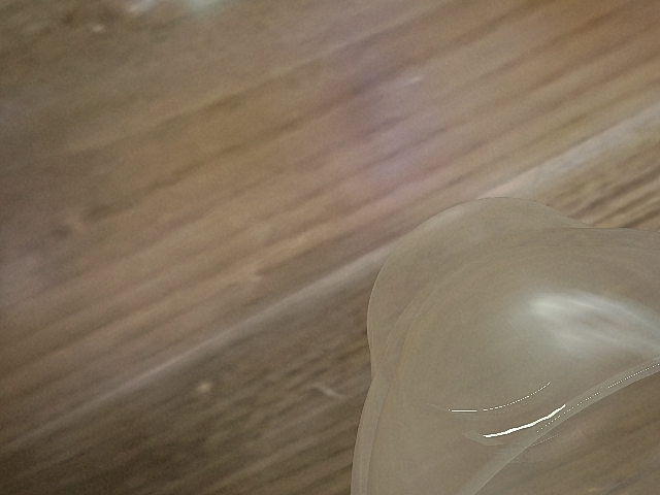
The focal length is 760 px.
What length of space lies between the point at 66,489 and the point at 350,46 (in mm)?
131

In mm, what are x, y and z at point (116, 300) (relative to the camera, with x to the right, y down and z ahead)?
(-51, 13, 180)

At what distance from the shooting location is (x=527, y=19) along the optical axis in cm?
16.8

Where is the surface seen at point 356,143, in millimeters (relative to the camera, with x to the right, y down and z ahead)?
(6, -24, 173)

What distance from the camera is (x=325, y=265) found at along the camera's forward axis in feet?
0.599

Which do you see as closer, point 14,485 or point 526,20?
point 526,20

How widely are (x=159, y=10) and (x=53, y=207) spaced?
1.97 inches

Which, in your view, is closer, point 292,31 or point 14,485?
point 292,31

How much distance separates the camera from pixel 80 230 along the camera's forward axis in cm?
17.4

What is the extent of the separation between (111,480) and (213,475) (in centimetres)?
2.6

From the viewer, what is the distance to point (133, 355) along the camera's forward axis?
0.607 feet

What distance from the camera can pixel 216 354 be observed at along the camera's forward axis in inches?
7.37

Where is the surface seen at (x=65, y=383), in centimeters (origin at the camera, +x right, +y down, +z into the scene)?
(-6.5, 3.3, 18.6)

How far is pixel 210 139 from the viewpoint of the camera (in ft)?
0.557

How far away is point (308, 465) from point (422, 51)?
10.9cm

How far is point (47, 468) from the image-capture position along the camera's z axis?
19.3 cm

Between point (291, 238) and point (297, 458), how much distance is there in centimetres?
6.1

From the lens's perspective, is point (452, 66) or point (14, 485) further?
point (14, 485)

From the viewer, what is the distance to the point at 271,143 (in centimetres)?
17.1

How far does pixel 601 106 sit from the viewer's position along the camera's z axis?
0.176 metres
